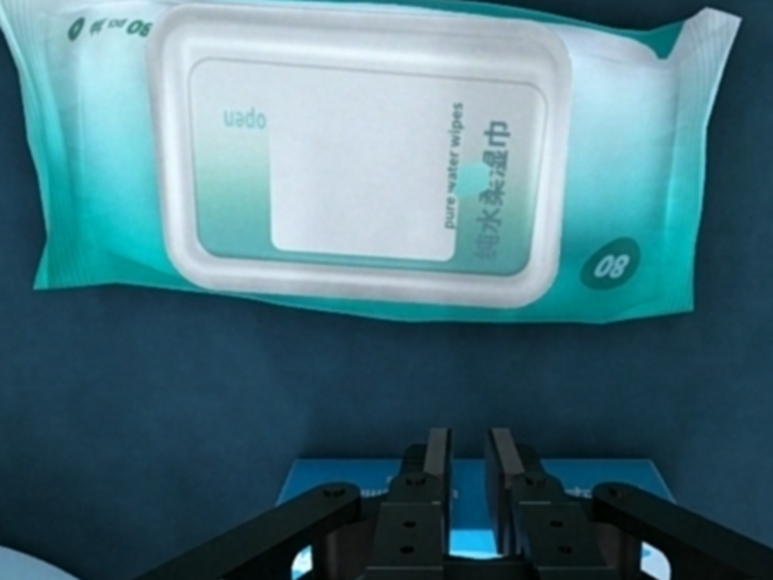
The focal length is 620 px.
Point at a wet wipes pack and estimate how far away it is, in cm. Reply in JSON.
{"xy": [421, 212], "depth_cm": 15.7}
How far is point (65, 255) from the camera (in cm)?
19.2
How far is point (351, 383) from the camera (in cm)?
23.0
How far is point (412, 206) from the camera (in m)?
0.156
